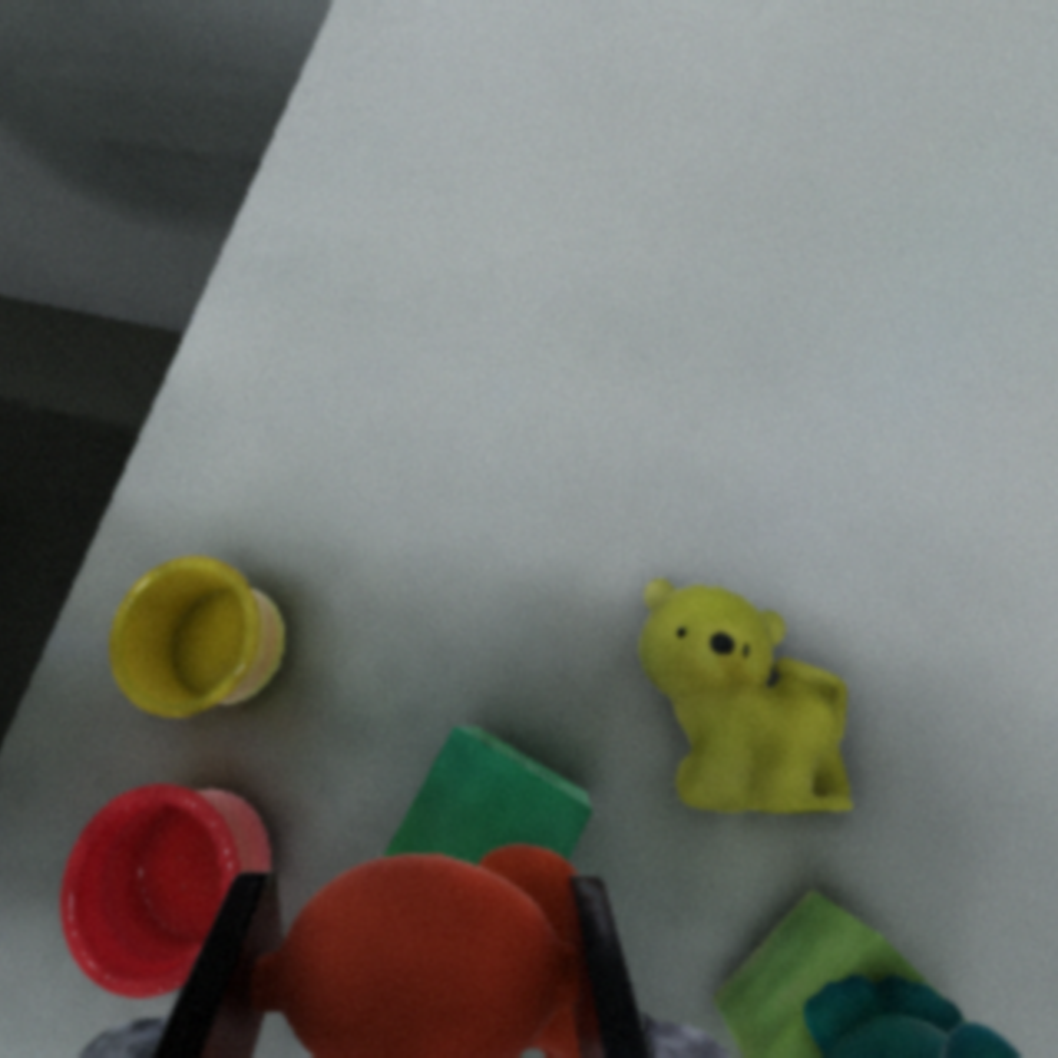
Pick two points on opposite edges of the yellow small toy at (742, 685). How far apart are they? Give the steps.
True size ≈ 7.4 cm
Edges: (738, 595), (749, 809)
Size in pixels = √((749 − 738)² + (809 − 595)²) = 214 px
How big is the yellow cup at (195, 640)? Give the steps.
True size ≈ 6.4 cm
Edges: (172, 559), (214, 707)
Size in pixels = √((214 − 172)² + (707 − 559)²) = 154 px
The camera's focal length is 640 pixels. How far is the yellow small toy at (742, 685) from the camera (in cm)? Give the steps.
Distance from the camera = focal length × true size ÷ size in pixels = 640 × 7.4 ÷ 214 = 22.1 cm
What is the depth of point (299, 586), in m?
0.299
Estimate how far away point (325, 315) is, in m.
0.340
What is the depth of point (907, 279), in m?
0.299
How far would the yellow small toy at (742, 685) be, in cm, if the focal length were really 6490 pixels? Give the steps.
Distance from the camera = focal length × true size ÷ size in pixels = 6490 × 7.4 ÷ 214 = 224.4 cm
